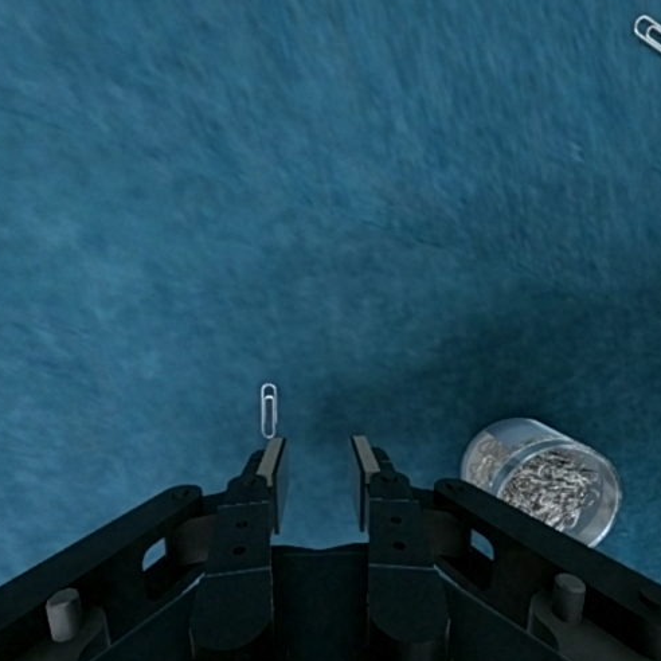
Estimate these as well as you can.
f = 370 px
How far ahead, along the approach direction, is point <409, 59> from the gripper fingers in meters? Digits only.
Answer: 0.044
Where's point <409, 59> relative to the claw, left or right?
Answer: right
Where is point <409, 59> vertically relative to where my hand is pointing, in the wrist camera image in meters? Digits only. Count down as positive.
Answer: -0.168
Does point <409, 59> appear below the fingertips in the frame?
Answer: no
